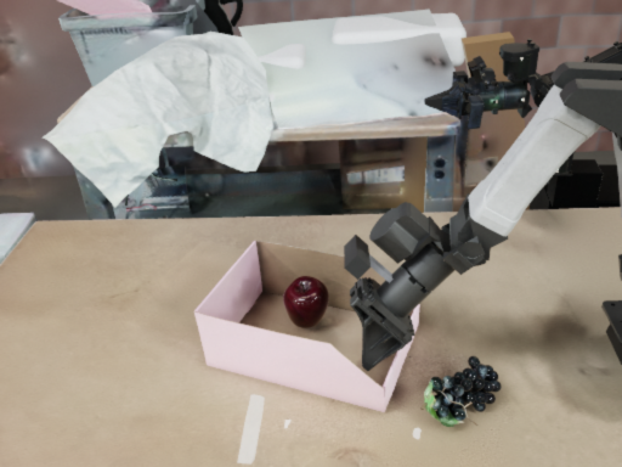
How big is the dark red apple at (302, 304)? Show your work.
True size: about 8.6 cm
Opposite edges: (289, 318), (324, 283)
Apparent size = sqrt((324 - 289)^2 + (318 - 283)^2) = 49 px
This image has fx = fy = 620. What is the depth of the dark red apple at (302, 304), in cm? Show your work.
Depth = focal length * true size / apparent size = 620 * 8.6 / 49 = 108.8 cm
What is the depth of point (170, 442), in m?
0.893
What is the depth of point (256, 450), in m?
0.871
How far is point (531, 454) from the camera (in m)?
0.838
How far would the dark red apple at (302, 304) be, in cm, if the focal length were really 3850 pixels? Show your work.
Depth = focal length * true size / apparent size = 3850 * 8.6 / 49 = 675.7 cm
